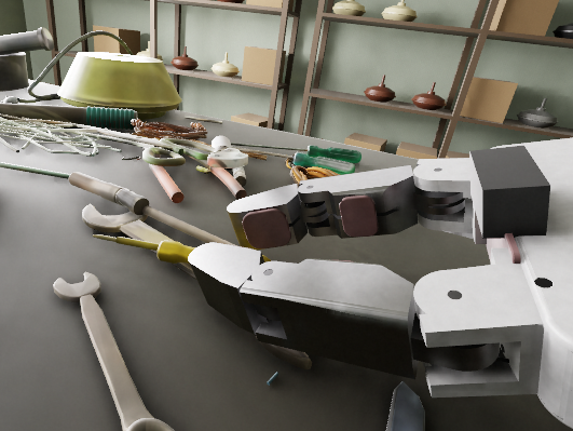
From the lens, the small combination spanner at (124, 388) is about 0.16 metres away.
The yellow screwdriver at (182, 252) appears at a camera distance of 0.24 metres.
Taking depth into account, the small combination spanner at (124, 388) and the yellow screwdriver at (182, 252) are 0.10 metres apart.
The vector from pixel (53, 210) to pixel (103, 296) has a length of 0.13 metres.
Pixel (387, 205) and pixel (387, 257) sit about 0.10 metres from each other.
